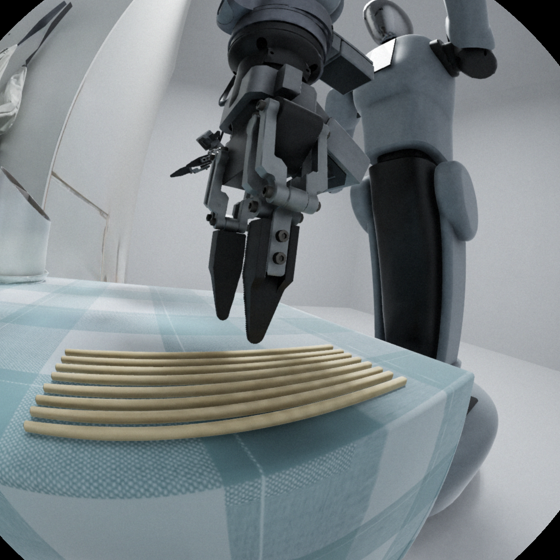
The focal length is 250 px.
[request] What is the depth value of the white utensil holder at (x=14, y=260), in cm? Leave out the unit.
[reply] 21.8
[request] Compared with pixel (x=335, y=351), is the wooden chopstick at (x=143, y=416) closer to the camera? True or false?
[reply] True
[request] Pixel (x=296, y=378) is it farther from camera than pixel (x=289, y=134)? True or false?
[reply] True
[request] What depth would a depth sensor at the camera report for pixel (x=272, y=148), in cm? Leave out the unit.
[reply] 9.7
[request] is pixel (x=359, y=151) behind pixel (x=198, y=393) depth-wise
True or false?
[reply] True
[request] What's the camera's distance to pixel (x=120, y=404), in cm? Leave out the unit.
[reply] 7.6
